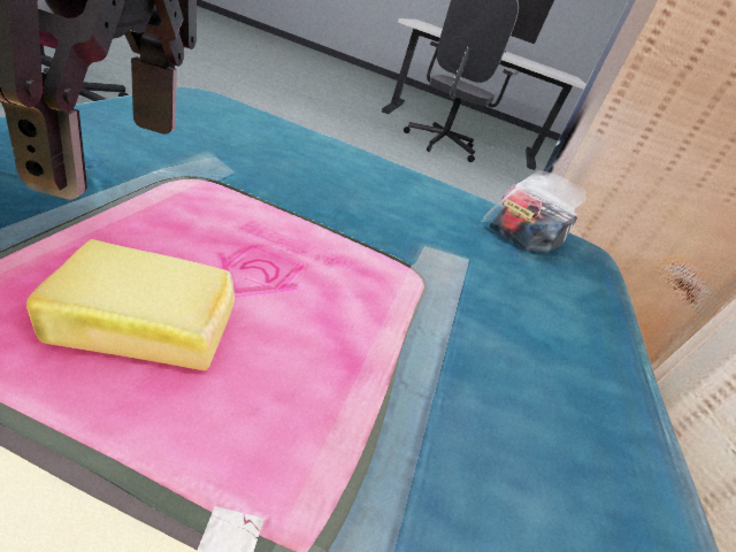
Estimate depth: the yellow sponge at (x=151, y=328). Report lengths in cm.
About 24.0 cm.

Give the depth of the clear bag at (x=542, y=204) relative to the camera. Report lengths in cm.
About 51.6 cm.

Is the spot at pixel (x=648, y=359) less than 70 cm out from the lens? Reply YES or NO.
YES.

